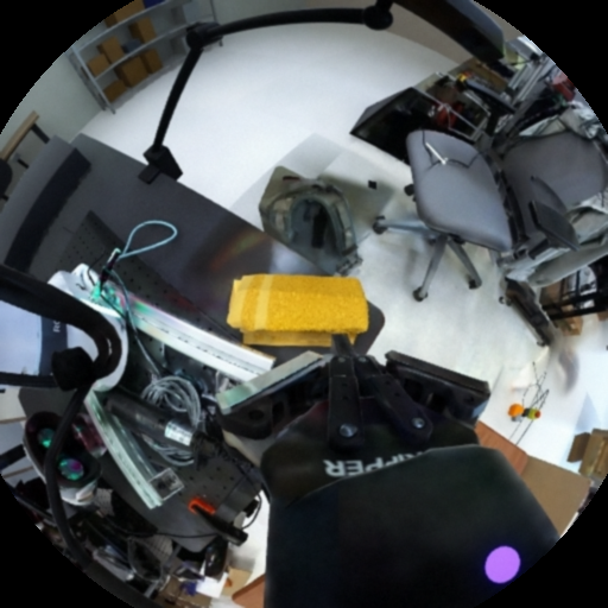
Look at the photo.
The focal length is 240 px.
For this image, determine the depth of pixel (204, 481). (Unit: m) Approx. 0.28m.
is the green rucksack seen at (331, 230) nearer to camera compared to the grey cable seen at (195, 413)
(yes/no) No.
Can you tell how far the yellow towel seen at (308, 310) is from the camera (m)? Approx. 0.28m.
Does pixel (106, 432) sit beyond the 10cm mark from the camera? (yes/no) Yes.
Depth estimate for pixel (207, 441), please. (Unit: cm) Approx. 26cm.
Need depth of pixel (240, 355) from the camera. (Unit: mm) Approx. 282mm.
